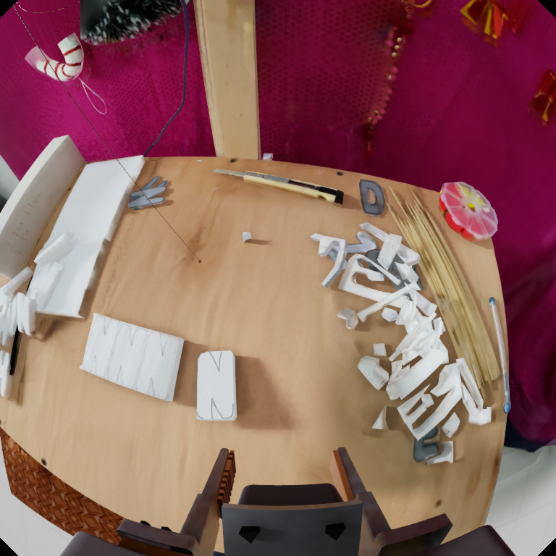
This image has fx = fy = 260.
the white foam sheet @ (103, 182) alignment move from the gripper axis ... left 27.5 centimetres, up 24.0 centimetres
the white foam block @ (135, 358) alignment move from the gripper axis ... left 14.4 centimetres, up 1.4 centimetres
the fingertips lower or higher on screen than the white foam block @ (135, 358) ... lower
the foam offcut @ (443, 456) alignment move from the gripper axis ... right 16.2 centimetres, down 8.2 centimetres
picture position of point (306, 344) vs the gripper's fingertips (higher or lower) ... higher
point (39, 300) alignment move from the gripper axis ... left 30.7 centimetres, up 6.6 centimetres
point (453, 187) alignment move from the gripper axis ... right 25.3 centimetres, up 22.3 centimetres
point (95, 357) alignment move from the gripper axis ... left 19.7 centimetres, up 0.9 centimetres
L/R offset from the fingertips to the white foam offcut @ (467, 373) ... right 18.9 centimetres
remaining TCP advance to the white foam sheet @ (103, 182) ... 21.9 centimetres
